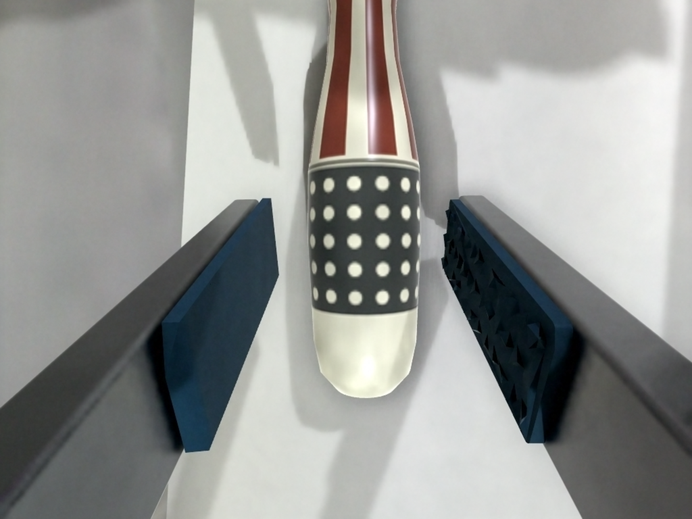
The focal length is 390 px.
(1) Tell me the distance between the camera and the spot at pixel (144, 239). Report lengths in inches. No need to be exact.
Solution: 7 inches
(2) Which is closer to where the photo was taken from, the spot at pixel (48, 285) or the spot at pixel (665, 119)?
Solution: The spot at pixel (665, 119)
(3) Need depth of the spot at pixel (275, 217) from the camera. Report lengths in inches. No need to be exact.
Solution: 5 inches
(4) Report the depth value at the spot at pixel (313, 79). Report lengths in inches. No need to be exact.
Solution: 5 inches
